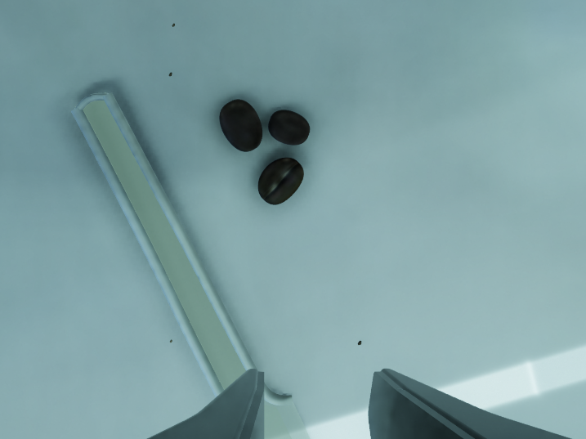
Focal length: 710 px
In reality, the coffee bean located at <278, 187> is 12 mm wide.
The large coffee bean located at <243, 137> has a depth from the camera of 161 mm.
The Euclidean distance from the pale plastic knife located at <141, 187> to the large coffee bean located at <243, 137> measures 27 mm.
